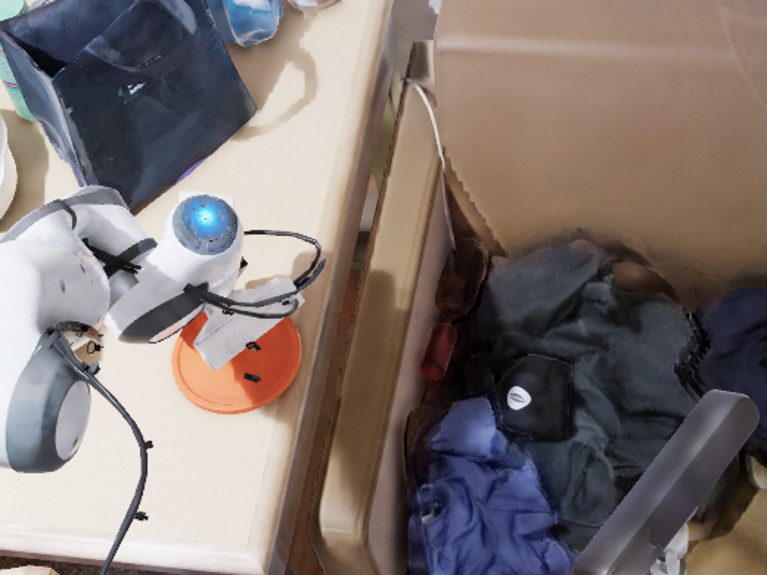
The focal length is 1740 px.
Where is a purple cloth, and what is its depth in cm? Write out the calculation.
Position in the image: (481, 550)
Edge pixels: (420, 512), (544, 491)
Apparent size = sqrt((544 - 420)**2 + (512 - 491)**2) = 126 px
Real size ~ 15.6 cm
Depth = focal length * real size / apparent size = 1740 * 15.6 / 126 = 215.4 cm
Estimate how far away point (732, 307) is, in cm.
227.2
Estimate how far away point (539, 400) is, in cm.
218.6
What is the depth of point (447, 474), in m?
2.189
